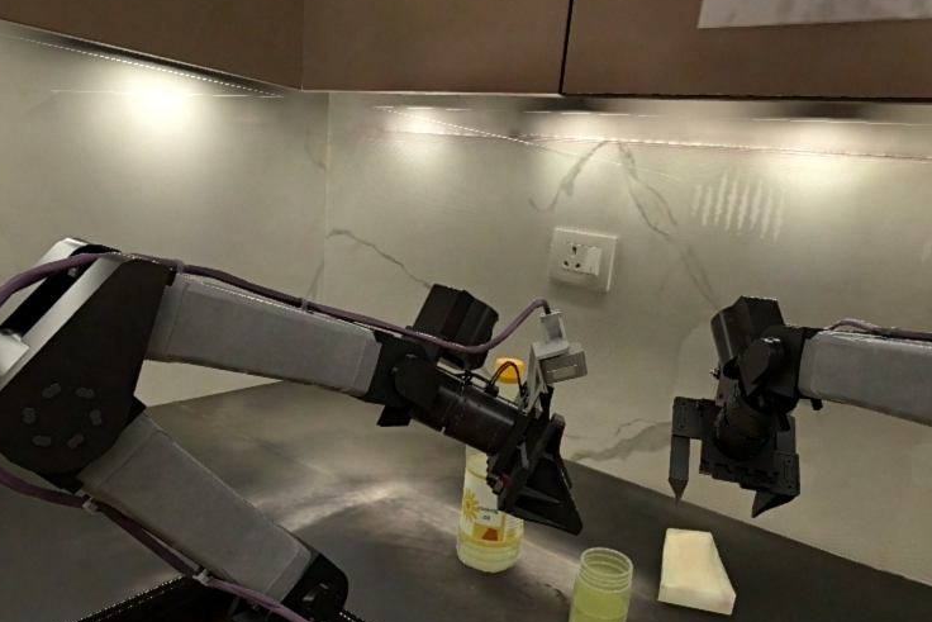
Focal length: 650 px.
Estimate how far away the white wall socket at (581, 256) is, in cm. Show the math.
Real size ≈ 8.5 cm
Edge pixels: (577, 283), (585, 233)
Size in pixels = √((585 − 577)² + (283 − 233)²) = 51 px
Distance from the camera = focal length × real size ÷ size in pixels = 650 × 8.5 ÷ 51 = 108.3 cm
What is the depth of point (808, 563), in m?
0.93
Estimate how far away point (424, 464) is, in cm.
111.5
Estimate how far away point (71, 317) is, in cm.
33.1
